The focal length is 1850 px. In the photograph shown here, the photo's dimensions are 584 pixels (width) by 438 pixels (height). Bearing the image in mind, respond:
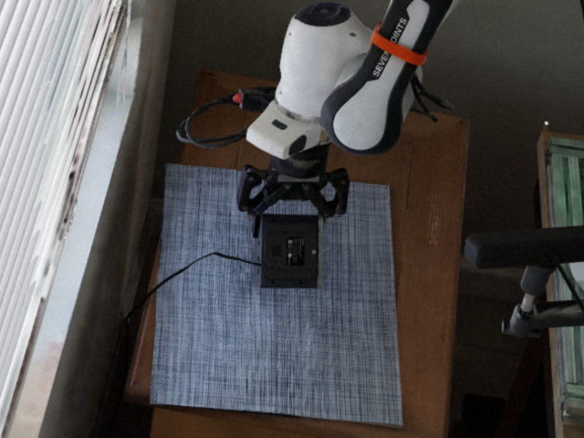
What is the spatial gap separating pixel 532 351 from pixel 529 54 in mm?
649

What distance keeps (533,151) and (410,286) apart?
0.718 metres

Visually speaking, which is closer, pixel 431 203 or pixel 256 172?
pixel 256 172

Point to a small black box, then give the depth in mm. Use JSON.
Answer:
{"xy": [292, 258], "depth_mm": 2450}

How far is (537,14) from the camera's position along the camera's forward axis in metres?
3.011

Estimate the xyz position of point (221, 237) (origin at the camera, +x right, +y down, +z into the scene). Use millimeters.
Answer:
(-99, 26, 2596)

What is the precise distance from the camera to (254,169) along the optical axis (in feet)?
7.958

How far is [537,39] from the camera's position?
3.047 m

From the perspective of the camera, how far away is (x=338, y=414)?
7.888ft

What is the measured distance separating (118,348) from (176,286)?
0.700 metres

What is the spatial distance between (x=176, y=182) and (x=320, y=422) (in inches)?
18.03

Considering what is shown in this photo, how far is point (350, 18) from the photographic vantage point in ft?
7.499

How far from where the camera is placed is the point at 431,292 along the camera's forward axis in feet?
8.475

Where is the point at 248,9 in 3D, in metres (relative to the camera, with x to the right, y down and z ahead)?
(-0.072, -0.349, 3.079)

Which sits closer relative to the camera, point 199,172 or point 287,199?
point 287,199

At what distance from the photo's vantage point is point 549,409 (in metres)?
2.429

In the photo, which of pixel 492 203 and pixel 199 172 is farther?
pixel 492 203

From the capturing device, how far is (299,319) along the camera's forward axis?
98.91 inches
